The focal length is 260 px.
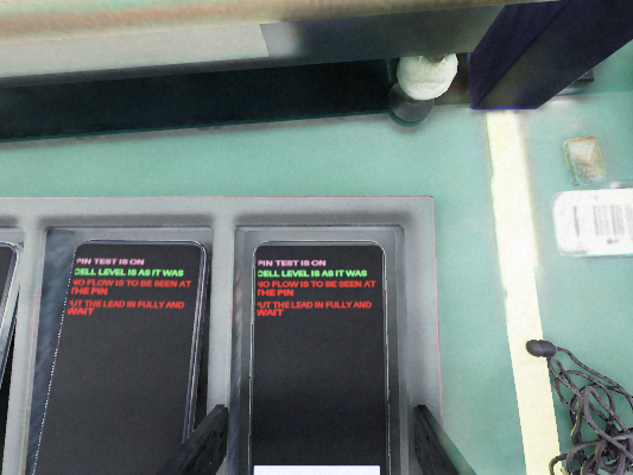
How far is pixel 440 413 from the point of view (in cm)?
12.4

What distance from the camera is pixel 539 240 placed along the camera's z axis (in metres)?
0.15

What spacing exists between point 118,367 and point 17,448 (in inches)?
2.35

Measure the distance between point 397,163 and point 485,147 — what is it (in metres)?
0.06

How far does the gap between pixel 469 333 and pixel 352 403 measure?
78 millimetres

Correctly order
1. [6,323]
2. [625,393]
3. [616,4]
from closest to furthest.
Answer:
1. [616,4]
2. [625,393]
3. [6,323]

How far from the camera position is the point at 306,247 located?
0.468 ft

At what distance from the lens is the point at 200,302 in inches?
5.60

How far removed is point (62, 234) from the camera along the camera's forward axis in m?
0.15

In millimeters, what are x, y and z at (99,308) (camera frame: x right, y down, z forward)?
(-114, 37, 144)

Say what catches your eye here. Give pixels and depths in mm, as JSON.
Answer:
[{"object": "tangled black cord", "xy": [544, 346], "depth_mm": 135}]

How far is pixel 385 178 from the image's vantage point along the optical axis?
0.16 meters

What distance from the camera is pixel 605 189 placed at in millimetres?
147

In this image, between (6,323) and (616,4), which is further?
(6,323)

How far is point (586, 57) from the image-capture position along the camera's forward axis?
0.11 m

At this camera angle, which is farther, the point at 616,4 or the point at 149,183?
the point at 149,183

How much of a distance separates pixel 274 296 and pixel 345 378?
0.06 meters

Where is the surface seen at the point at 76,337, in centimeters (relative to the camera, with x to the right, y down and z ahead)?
(-12.4, 5.2, 14.2)
